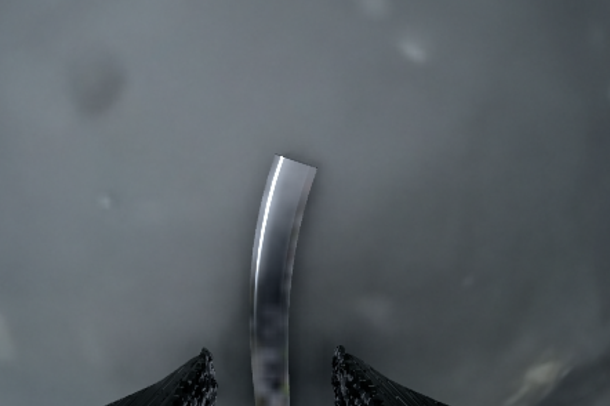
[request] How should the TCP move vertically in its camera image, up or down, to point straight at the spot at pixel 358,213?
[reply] Up
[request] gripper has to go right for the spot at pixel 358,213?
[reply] Yes
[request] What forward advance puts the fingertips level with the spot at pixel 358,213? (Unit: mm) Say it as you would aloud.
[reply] Twelve millimetres
